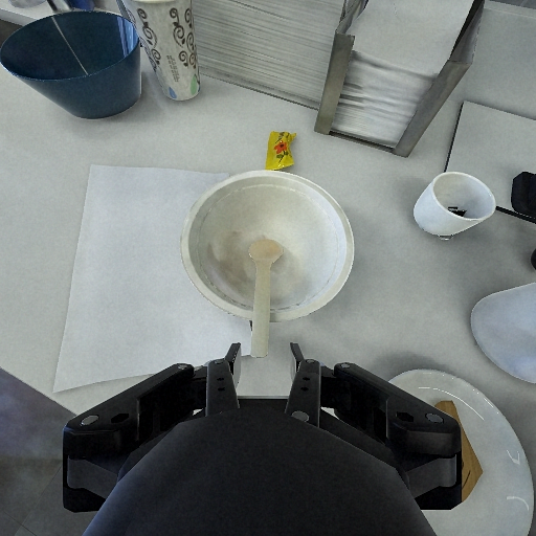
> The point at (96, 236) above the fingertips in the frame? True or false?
True.
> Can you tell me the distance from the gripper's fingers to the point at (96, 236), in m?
Approximately 0.239 meters.
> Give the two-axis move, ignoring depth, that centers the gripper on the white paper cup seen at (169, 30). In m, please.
0.120 meters to the left, then 0.363 meters up.
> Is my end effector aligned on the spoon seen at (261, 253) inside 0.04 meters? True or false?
False.
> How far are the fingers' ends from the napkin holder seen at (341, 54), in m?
Approximately 0.324 meters.
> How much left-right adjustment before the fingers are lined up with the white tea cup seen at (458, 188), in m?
0.217 meters to the right.
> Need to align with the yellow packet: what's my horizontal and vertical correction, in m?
0.020 meters to the right, then 0.233 meters up.
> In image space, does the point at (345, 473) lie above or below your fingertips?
Below.
